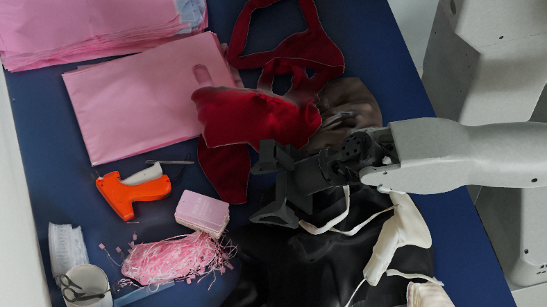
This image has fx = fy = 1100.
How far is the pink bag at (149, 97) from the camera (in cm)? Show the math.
Actual span ≈ 30.2 cm
Endpoints: (77, 119), (229, 73)
Span in pixels = √((229 − 77)² + (119 − 73)²) = 159 px
Distance = focal length × actual span / span in pixels = 1100 × 30.2 / 159 = 208.9 cm
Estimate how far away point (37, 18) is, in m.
2.161
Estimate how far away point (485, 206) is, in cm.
248.2
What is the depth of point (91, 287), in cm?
191.1
